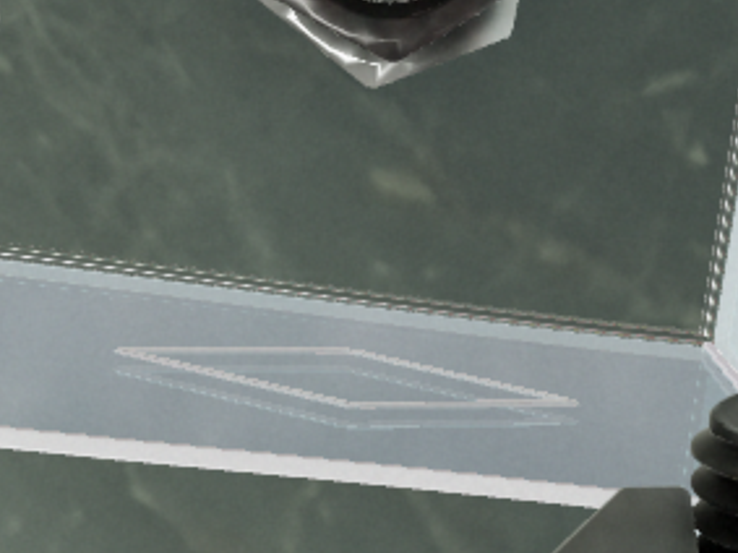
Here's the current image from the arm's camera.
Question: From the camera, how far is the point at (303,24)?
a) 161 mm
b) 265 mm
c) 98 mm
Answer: a

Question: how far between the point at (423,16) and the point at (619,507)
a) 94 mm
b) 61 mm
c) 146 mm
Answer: b

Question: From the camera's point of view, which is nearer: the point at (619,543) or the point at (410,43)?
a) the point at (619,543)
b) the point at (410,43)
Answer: a

